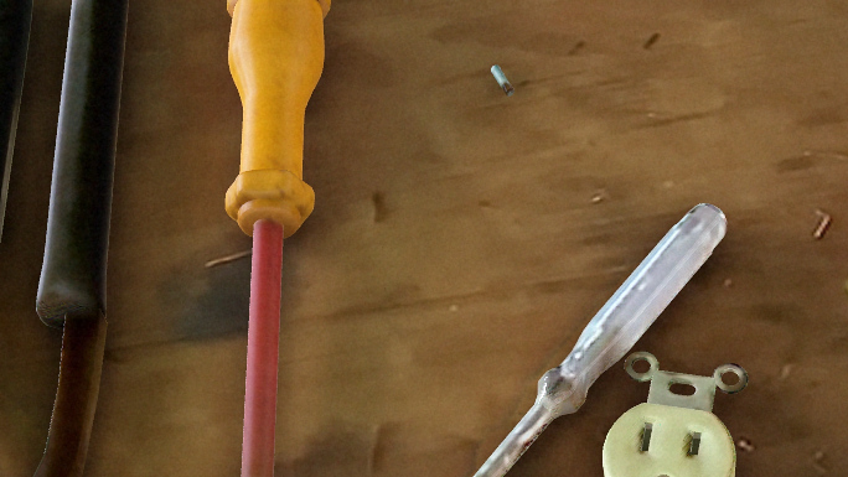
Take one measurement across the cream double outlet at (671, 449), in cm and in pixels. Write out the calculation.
Actual span ≈ 3.4 cm
Opposite edges: (605, 441), (736, 458)
Span in the image = √((736 - 605)² + (458 - 441)²) = 132 px
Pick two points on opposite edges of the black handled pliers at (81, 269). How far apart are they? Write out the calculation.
Actual span ≈ 1.8 cm
Opposite edges: (43, 264), (106, 273)
Span in the image = √((106 - 43)² + (273 - 264)²) = 64 px
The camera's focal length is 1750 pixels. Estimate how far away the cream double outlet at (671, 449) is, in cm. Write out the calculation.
Depth = focal length × actual span / span in the image = 1750 × 3.4 / 132 = 45.1 cm
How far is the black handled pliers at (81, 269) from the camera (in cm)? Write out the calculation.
Depth = focal length × actual span / span in the image = 1750 × 1.8 / 64 = 49.2 cm
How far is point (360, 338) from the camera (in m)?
0.501
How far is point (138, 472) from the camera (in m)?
0.482
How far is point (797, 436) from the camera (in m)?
0.472
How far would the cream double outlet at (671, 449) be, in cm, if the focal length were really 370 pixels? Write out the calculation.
Depth = focal length × actual span / span in the image = 370 × 3.4 / 132 = 9.5 cm
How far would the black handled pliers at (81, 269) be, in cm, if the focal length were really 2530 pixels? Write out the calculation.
Depth = focal length × actual span / span in the image = 2530 × 1.8 / 64 = 71.2 cm
